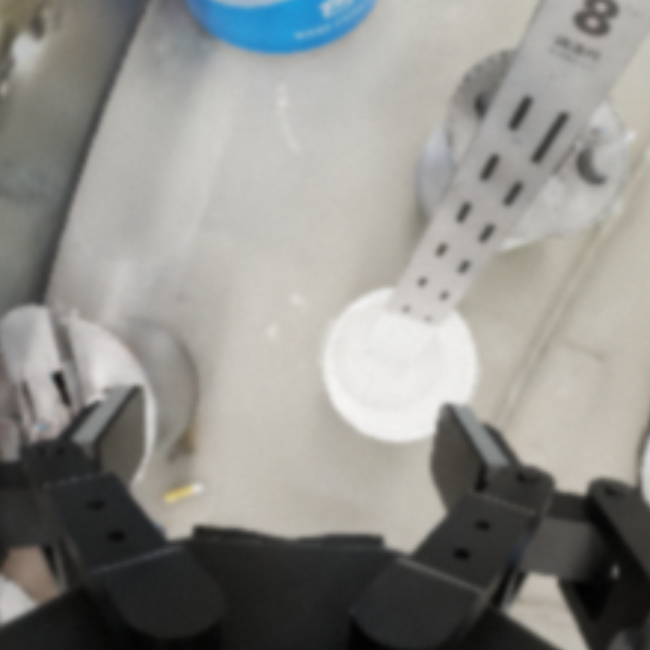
How much farther from the viewer is point (419,117) than the grey mixing ruler at (586,25) in inches? Round it. Digits only.
=> 11
Nearer to camera: point (482,241), or point (648,262)?
=> point (482,241)
Where along the depth axis is point (479,473), counting from the camera in inches? Round it. Digits only.
=> 5
What's the distance from my viewpoint to point (523,138) in inches? Round it. Digits only.
=> 8
Distance from camera to point (592,212): does it exceed 30 inches?
=> No.
Tell me how far it is between point (648,262) and the grey mixing ruler at (586,25). (in inches) Round it. Digits only.
=> 14
Report the point-to-point distance between point (592,212) and point (523,138). (in inches) Round it. Digits only.
=> 5
